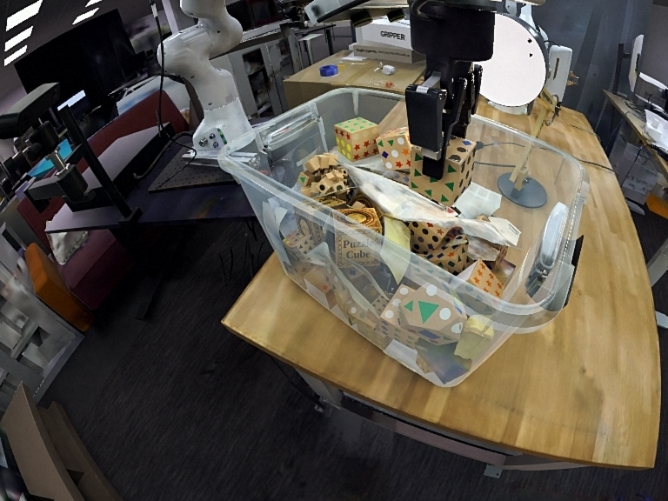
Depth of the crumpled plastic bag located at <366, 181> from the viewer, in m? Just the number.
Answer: 0.425
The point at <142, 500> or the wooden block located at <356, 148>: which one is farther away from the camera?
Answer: point at <142, 500>
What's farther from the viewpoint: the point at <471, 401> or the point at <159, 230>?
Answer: point at <159, 230>
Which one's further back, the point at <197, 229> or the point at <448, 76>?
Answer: point at <197, 229>
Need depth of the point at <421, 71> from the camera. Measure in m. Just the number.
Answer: 1.349
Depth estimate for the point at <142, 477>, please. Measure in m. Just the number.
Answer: 0.846
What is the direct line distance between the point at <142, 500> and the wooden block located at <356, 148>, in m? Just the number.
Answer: 1.612
